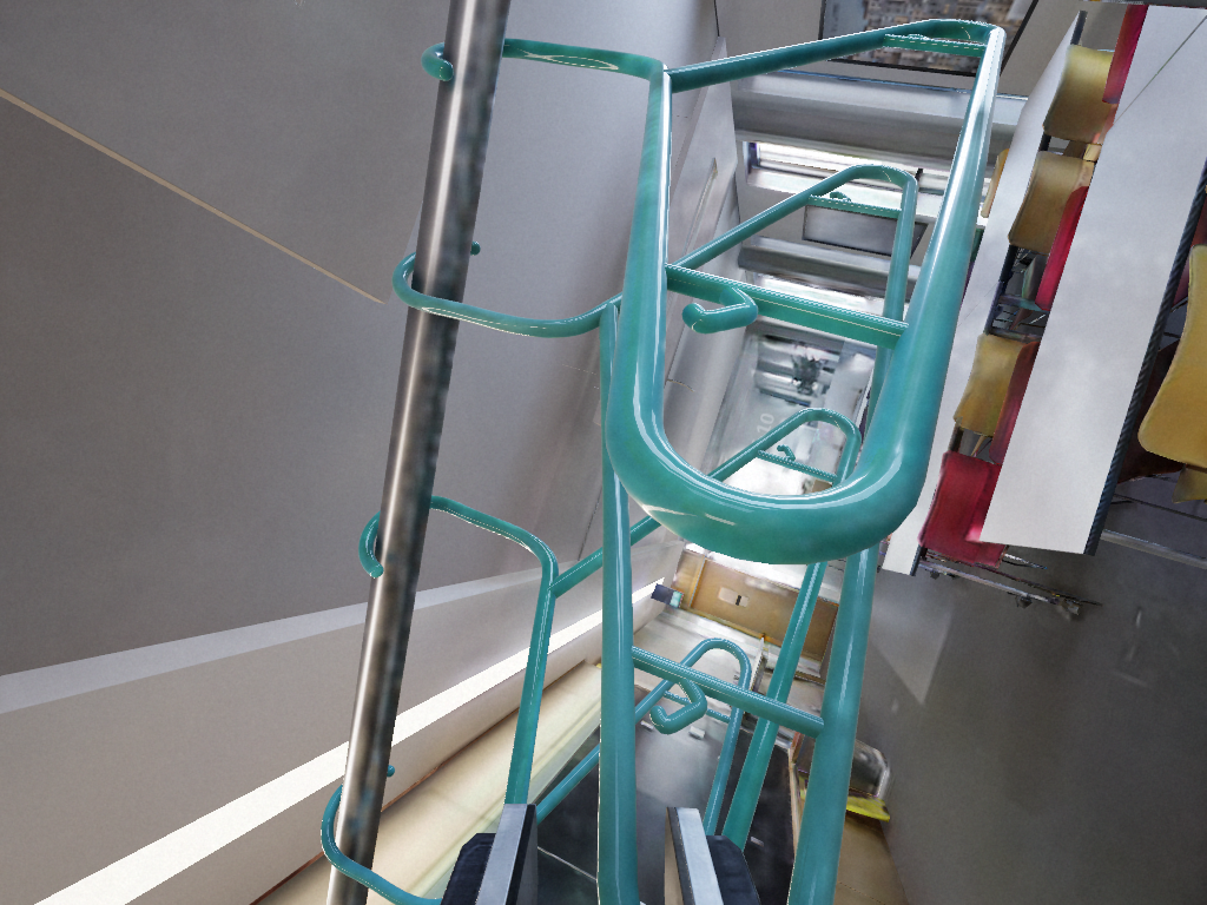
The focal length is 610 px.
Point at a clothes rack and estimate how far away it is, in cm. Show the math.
Location: (407, 441)
Edge pixels: (370, 585), (415, 591)
Span in the image = √((415 − 370)² + (591 − 585)²) = 45 px
True span ≈ 2.4 cm
Distance = focal length × true span ÷ span in the image = 610 × 2.4 ÷ 45 = 32.5 cm
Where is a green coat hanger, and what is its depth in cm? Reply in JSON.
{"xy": [617, 636], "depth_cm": 15.6}
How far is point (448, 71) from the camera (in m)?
0.25
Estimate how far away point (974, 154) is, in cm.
17.7
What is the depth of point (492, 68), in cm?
26.8
